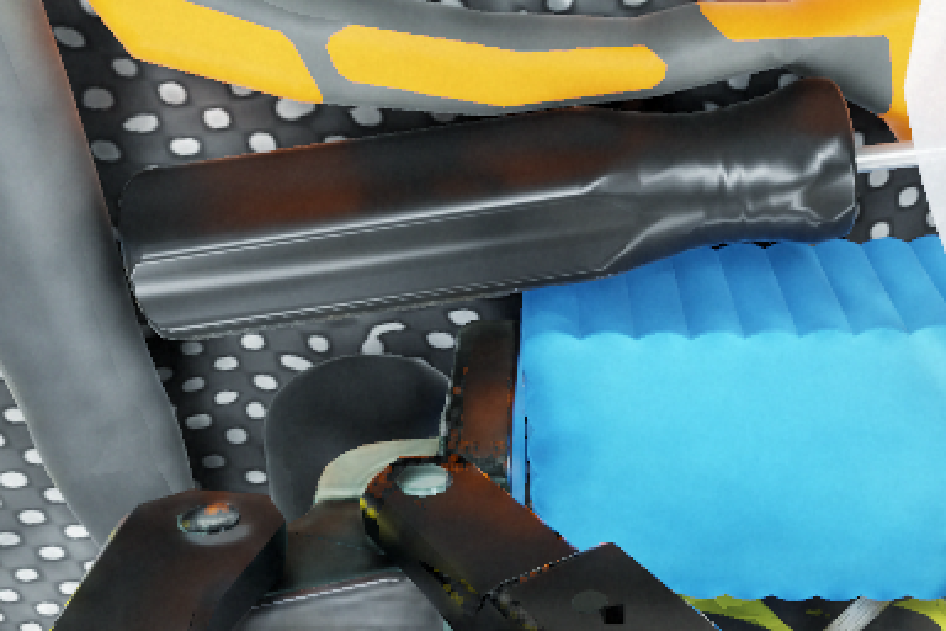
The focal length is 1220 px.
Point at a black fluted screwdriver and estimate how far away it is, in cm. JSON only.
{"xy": [220, 210], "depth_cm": 15.0}
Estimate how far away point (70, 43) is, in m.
0.153
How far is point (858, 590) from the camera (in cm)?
17.9
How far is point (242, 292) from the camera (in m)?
0.153
